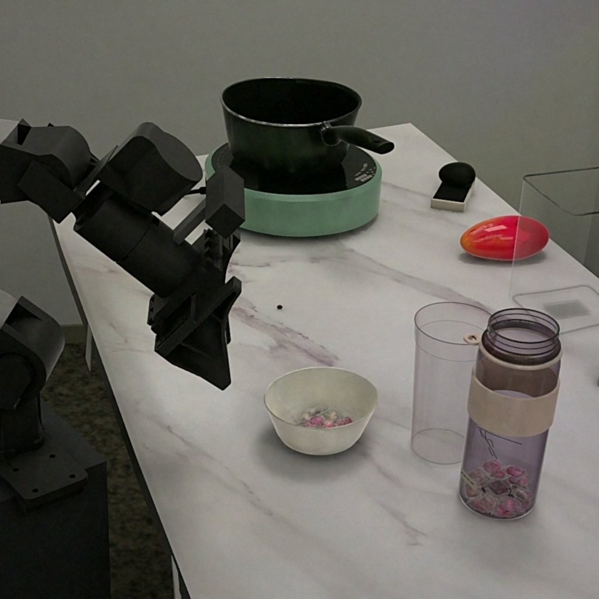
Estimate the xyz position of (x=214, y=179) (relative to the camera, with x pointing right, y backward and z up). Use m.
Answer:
(-0.079, -1.142, 0.111)

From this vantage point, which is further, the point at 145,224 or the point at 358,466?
the point at 358,466

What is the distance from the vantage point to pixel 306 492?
1.221 m

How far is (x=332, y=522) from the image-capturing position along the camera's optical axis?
3.881ft

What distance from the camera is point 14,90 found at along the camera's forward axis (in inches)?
104.91

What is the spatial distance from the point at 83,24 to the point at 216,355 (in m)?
1.650

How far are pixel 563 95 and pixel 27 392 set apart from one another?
6.655 ft

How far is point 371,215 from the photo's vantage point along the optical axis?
5.773 ft

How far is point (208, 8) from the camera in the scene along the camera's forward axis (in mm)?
2658

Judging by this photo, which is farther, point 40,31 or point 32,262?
point 32,262

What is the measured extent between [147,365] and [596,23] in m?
1.816

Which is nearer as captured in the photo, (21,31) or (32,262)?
(21,31)

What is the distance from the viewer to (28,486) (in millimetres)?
1189

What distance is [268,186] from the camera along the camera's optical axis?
1.701 m

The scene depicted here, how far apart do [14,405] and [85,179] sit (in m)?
0.238

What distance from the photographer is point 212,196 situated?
1115 millimetres

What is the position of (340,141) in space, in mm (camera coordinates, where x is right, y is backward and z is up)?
(55, -1659, 212)
